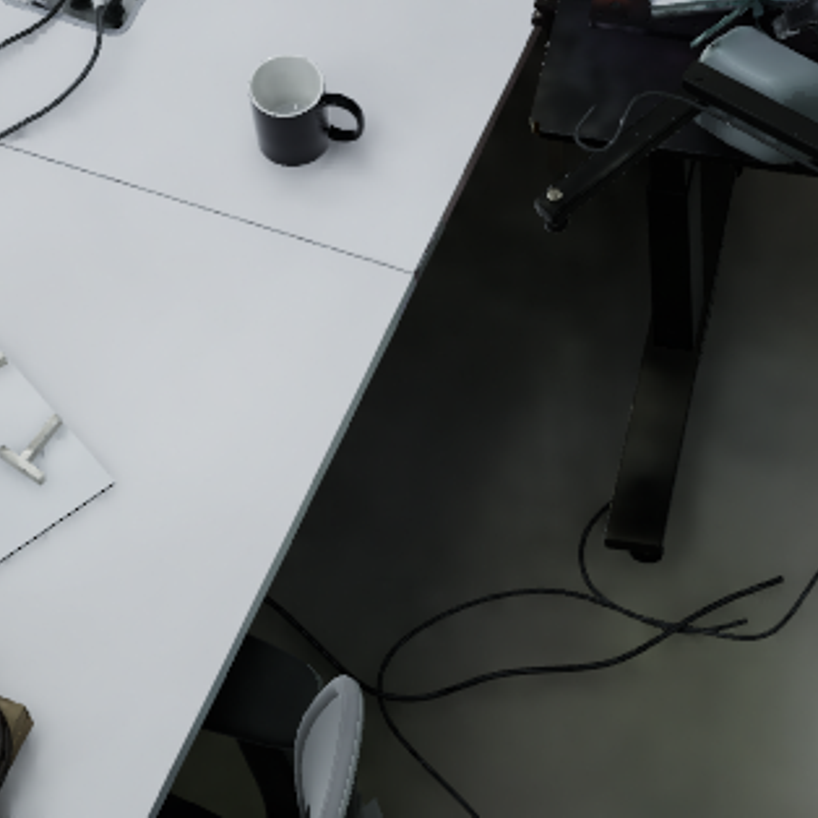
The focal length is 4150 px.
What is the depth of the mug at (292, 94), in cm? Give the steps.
Physical size ≈ 12.1 cm
Edges: (273, 55), (322, 153)
Size in pixels = √((322 − 273)² + (153 − 55)²) = 110 px
Distance = focal length × physical size ÷ size in pixels = 4150 × 12.1 ÷ 110 = 456.5 cm
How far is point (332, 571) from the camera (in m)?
5.03
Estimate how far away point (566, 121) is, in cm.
431.0
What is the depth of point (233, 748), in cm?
488.8
